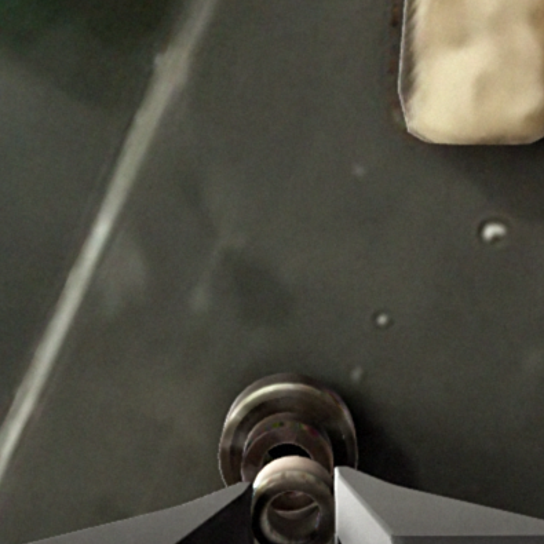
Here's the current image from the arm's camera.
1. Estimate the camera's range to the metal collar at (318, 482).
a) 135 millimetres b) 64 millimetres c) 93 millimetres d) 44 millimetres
a)
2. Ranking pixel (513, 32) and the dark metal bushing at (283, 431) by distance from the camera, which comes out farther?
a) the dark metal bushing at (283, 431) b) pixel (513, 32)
a)
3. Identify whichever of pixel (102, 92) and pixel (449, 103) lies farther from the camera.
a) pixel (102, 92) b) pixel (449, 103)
a)
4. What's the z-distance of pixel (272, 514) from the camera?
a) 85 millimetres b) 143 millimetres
b)
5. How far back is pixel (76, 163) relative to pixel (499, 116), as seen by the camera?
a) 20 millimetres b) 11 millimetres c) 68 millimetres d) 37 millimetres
d)
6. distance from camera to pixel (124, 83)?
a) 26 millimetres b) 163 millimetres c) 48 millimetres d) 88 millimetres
b)
